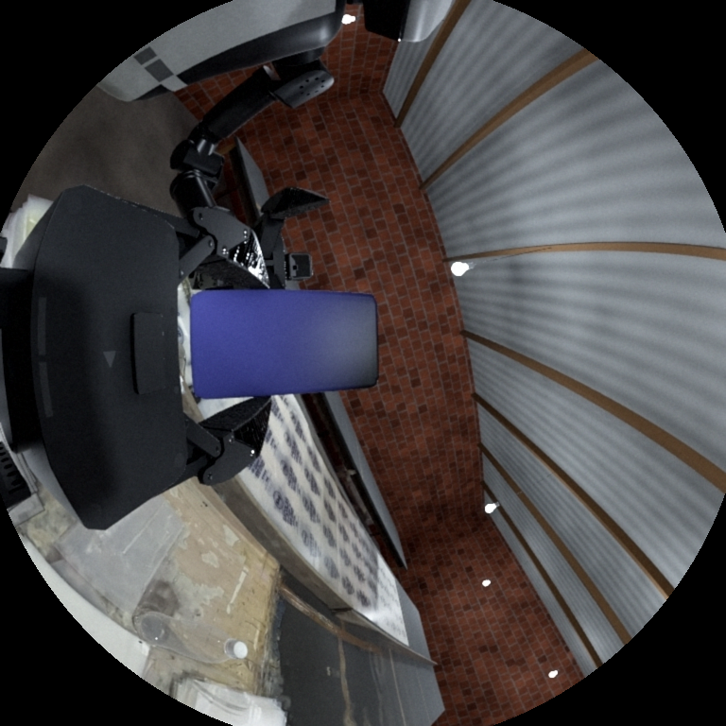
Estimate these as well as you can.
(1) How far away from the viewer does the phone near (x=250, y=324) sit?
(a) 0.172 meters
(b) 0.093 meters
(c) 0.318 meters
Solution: a
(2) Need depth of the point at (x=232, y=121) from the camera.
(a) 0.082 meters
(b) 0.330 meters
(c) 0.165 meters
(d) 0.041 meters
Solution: b
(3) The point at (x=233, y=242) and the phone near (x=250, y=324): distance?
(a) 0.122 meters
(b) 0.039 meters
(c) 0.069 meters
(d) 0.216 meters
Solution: c
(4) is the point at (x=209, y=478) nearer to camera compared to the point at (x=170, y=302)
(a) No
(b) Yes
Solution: a
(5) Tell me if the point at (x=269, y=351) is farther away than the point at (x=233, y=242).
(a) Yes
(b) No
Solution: a
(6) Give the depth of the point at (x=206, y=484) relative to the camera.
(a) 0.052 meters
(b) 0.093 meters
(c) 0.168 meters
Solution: b
